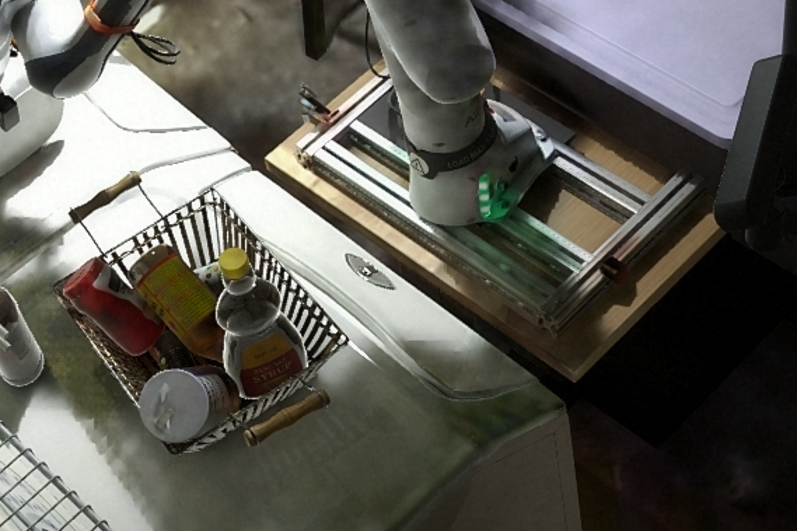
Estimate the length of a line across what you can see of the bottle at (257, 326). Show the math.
Actual size ≈ 8.0 cm
Edges: (224, 343), (284, 314)
Size in pixels = √((284 - 224)² + (343 - 314)²) = 67 px
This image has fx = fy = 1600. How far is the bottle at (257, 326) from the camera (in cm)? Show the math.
Distance = focal length × actual size / size in pixels = 1600 × 8.0 / 67 = 191.0 cm
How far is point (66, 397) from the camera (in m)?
2.067
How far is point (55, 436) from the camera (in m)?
2.031
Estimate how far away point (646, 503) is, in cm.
279.6
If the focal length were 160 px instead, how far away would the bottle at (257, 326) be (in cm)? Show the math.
Distance = focal length × actual size / size in pixels = 160 × 8.0 / 67 = 19.1 cm
